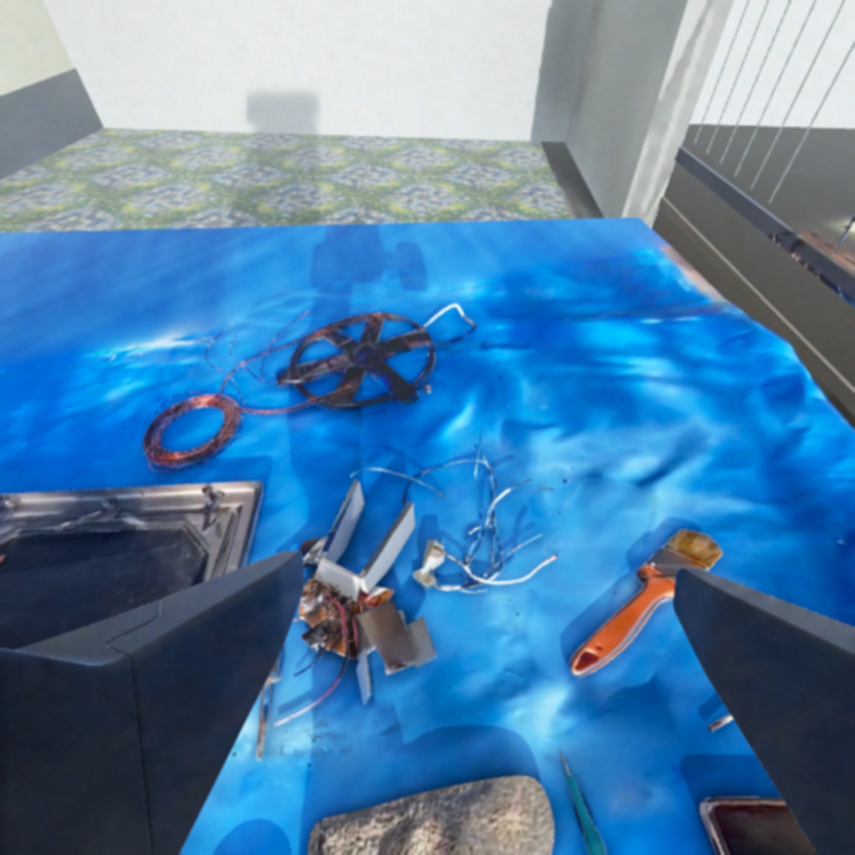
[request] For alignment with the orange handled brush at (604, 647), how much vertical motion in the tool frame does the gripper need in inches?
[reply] 6.9 in down
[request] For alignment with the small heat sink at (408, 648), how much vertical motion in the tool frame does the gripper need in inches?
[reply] 6.8 in down
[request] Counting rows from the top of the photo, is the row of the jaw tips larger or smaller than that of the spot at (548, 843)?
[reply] smaller
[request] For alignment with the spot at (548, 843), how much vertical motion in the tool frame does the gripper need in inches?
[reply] 9.8 in down
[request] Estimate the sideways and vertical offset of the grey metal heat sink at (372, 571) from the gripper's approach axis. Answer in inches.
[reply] 2.8 in left; 4.9 in down
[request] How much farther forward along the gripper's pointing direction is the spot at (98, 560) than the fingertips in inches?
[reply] 10.4 in
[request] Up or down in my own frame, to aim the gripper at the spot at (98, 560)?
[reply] down
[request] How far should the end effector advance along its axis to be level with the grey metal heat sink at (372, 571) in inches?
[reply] 9.4 in
